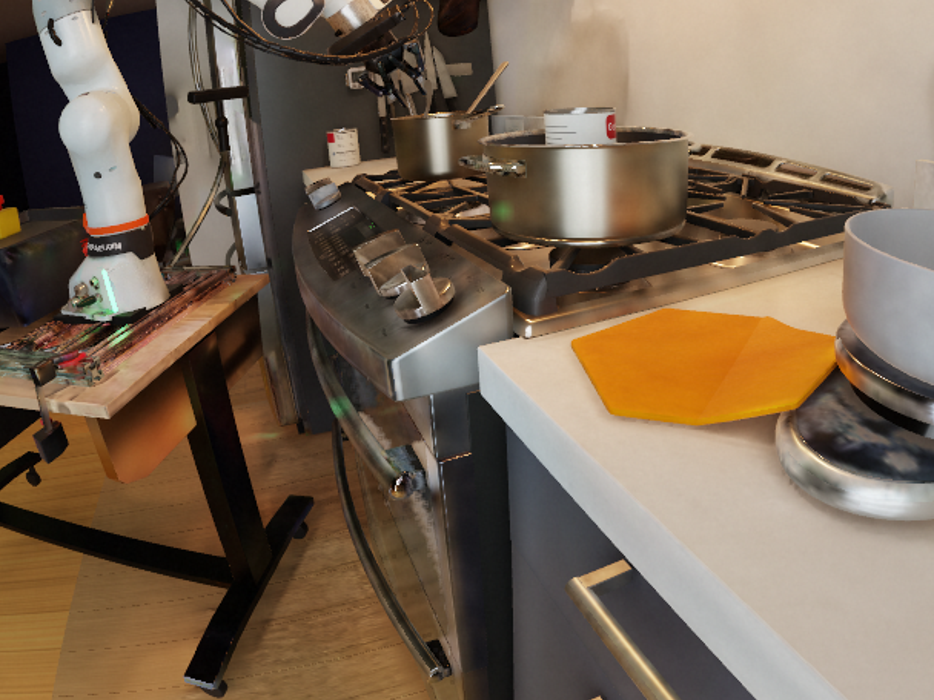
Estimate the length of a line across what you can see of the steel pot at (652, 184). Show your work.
Actual span: about 19.4 cm
Edges: (487, 191), (688, 184)
Span in pixels = sqrt((688 - 487)^2 + (191 - 184)^2) = 201 px
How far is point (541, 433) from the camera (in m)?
0.354
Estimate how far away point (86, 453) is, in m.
1.937
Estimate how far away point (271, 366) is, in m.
1.922
